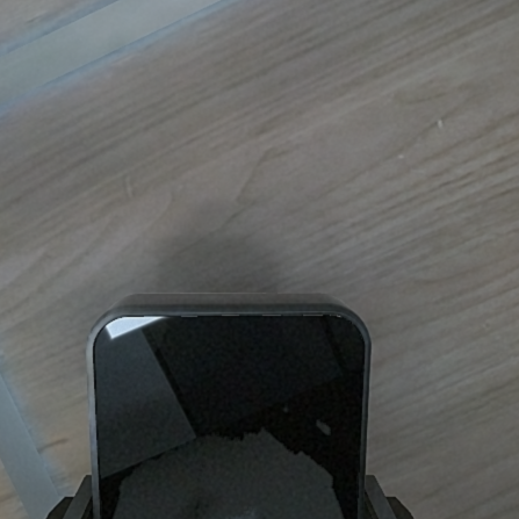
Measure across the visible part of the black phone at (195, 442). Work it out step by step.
True span ≈ 7.8 cm
Edges: (89, 442), (366, 442)
Span in pixels = 366 − 89 = 277 px
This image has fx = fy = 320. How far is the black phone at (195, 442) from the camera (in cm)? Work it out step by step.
Distance = focal length × true span ÷ span in pixels = 320 × 7.8 ÷ 277 = 9.0 cm
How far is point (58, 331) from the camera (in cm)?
15.0
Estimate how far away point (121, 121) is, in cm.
14.2
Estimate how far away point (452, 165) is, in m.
0.145
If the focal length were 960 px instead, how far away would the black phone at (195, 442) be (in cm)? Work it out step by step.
Distance = focal length × true span ÷ span in pixels = 960 × 7.8 ÷ 277 = 27.0 cm
